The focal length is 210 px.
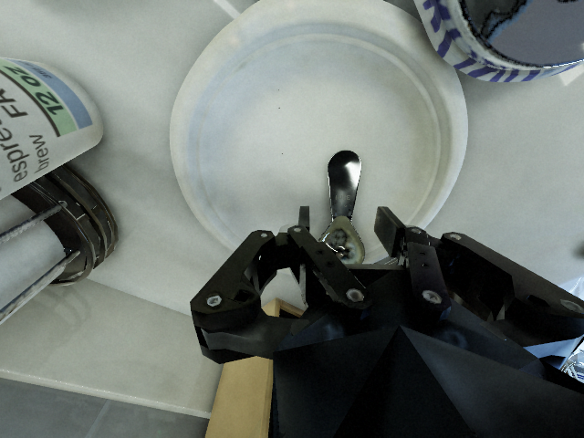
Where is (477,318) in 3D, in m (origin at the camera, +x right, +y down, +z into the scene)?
(0.065, 0.035, 0.073)

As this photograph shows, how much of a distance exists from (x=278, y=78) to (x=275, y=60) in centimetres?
1.2

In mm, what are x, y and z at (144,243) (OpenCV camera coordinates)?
(-166, 27, 251)

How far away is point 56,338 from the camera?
0.242m

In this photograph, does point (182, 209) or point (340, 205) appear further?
point (182, 209)

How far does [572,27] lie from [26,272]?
36.0 centimetres

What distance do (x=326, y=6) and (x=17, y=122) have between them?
173 millimetres

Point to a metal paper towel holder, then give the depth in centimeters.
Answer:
(41,199), 18.0 centimeters

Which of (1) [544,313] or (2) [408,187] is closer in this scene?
(1) [544,313]

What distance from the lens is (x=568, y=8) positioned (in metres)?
0.087

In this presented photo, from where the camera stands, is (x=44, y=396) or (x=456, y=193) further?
(x=44, y=396)

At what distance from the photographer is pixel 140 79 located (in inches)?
6.19

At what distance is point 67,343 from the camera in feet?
0.803

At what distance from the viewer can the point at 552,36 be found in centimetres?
9.3

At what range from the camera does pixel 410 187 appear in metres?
0.188

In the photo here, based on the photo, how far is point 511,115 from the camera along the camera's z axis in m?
0.156

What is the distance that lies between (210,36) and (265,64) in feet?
0.134

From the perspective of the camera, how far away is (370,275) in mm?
101

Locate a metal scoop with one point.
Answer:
[346,167]

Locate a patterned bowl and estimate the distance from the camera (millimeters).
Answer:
(428,18), 106 millimeters
